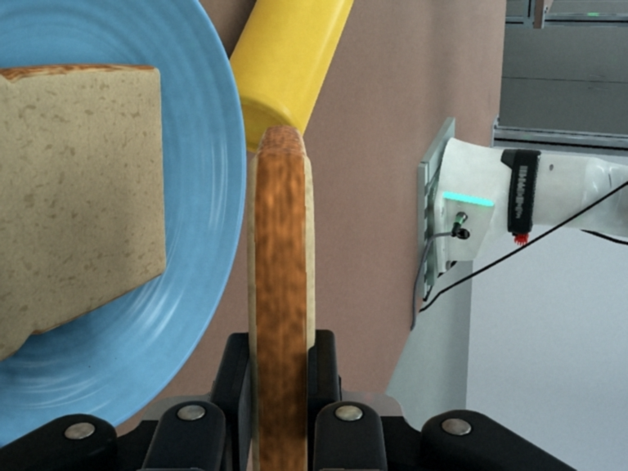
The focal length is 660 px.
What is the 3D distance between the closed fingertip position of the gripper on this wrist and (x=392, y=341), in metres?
0.818

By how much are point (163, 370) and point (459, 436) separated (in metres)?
0.228

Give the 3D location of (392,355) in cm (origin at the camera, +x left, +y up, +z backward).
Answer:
(-11.6, -17.6, -97.7)

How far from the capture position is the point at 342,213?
2.246 feet

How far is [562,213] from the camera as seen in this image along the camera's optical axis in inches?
38.54

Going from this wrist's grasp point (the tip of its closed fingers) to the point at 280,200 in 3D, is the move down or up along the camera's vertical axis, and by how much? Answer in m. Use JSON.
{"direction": "up", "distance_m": 0.041}

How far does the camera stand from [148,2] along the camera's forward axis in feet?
0.937

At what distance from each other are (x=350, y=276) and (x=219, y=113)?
0.426 m

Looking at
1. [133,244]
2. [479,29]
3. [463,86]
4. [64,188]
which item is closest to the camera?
[64,188]

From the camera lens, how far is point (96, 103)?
0.254 m

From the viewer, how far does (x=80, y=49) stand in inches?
10.67

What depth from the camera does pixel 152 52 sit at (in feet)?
0.994

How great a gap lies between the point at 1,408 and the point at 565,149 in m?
1.546

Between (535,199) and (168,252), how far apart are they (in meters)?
0.766

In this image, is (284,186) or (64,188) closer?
(284,186)

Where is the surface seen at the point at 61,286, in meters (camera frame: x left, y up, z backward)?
(0.094, -0.019, -0.248)

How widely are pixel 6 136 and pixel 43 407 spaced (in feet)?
0.369

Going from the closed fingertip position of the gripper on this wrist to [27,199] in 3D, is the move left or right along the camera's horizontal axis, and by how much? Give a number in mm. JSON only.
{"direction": "left", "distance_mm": 90}

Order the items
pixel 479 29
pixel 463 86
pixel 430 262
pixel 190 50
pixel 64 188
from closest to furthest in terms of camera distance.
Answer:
pixel 64 188 < pixel 190 50 < pixel 430 262 < pixel 463 86 < pixel 479 29

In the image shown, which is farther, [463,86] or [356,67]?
[463,86]

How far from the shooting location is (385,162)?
80.7 centimetres

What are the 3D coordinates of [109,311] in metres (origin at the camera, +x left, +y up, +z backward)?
(0.094, -0.035, -0.307)

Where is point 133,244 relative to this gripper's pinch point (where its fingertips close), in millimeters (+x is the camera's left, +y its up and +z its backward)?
(70, 29, -122)

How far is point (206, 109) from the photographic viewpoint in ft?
1.092

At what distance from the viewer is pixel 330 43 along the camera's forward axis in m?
0.432

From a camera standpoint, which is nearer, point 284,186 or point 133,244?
point 284,186
